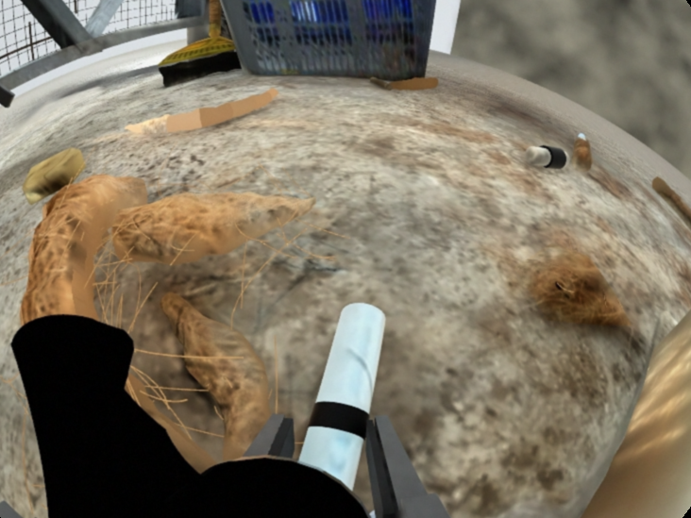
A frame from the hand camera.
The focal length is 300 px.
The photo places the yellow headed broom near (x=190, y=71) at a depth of 49.2 centimeters.
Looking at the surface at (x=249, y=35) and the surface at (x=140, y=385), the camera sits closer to the surface at (x=140, y=385).
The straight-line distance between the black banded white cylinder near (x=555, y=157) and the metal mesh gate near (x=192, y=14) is 92.9 centimeters.
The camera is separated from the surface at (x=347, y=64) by 52.3 centimeters.
